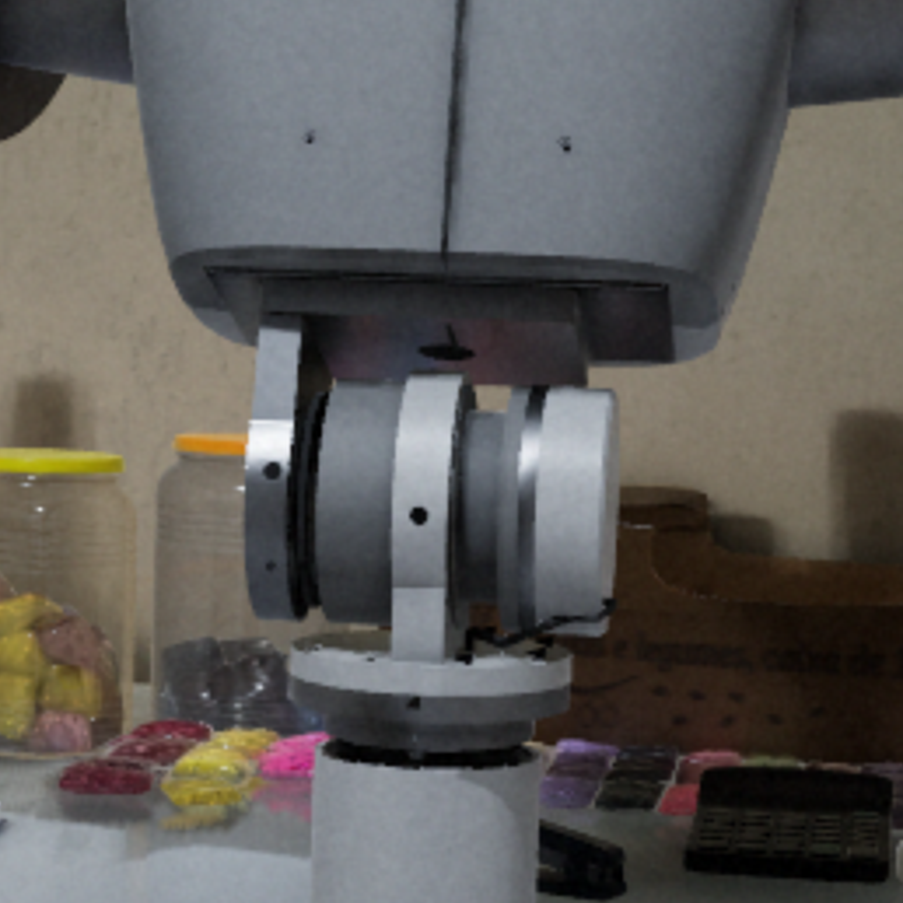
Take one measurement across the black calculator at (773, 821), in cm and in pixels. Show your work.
Real size ≈ 11.8 cm
Opposite edges: (693, 816), (892, 830)
Apparent size = √((892 - 693)² + (830 - 816)²) = 199 px
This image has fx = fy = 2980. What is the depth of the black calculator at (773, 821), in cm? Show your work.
Depth = focal length × real size / apparent size = 2980 × 11.8 / 199 = 176.7 cm
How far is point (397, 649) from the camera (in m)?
1.265
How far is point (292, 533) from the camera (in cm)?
127.7
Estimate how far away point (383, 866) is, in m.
1.278
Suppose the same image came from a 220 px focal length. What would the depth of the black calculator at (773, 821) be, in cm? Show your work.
Depth = focal length × real size / apparent size = 220 × 11.8 / 199 = 13.0 cm
